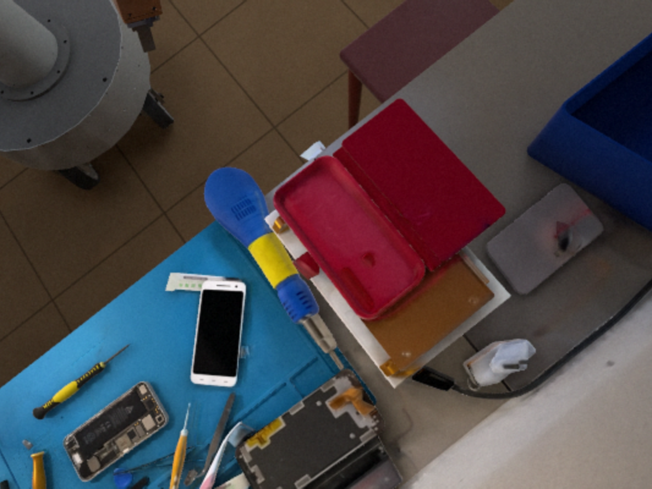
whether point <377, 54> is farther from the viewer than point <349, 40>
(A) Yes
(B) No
B

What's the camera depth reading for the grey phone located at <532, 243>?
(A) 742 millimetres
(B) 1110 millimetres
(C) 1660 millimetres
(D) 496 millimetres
D

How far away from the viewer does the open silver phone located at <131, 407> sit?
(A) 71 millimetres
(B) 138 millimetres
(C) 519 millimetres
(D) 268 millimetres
C

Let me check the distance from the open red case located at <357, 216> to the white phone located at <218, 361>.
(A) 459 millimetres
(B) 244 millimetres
B

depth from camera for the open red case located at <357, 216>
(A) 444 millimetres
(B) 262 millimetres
A

